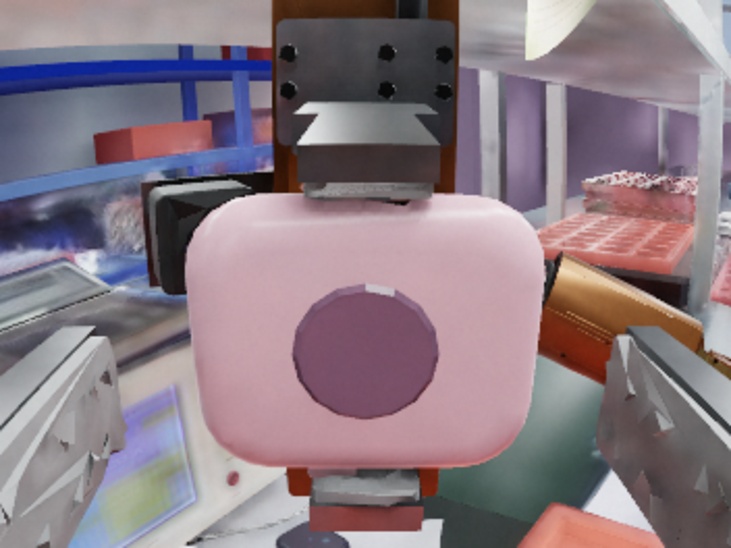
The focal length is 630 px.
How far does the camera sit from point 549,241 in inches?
51.36

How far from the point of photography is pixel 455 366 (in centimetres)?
7.8

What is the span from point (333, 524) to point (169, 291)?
3.07 inches

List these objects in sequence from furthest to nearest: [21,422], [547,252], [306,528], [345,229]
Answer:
[547,252] > [306,528] > [345,229] > [21,422]

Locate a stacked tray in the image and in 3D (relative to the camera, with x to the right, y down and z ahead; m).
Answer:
(607, 183), at (0.689, -0.271, 1.723)

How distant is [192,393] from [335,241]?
1.107 feet

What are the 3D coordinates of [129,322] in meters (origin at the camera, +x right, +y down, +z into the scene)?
(-0.149, 0.029, 0.383)

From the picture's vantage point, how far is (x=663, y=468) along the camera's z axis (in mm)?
55

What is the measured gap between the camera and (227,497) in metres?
0.416

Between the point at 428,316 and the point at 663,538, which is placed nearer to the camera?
the point at 663,538

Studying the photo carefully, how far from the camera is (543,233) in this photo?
1383mm

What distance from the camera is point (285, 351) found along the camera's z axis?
78 mm

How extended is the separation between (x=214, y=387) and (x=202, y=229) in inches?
0.80

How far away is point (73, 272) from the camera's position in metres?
0.477

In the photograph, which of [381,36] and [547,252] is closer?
[381,36]

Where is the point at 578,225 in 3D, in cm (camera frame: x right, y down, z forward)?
(53.2, -13.1, 153.4)

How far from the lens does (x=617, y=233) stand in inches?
54.61
